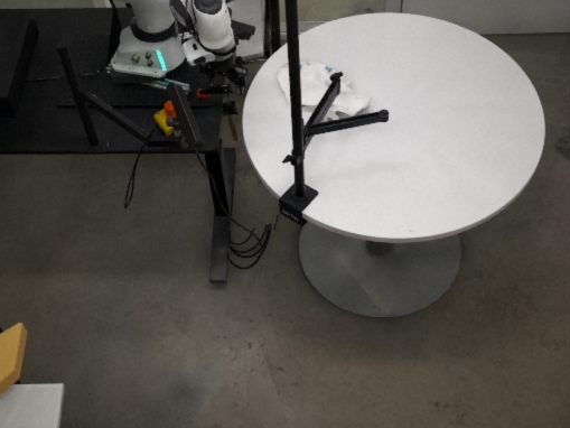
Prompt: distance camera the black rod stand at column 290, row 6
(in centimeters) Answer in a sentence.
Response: The camera is separated from the black rod stand at column 290, row 6 by 196 centimetres.

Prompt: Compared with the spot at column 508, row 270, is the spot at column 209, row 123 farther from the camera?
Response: no

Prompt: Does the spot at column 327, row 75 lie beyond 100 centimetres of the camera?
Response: yes

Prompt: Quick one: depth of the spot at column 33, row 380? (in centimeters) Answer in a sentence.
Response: The photo places the spot at column 33, row 380 at a depth of 300 centimetres.

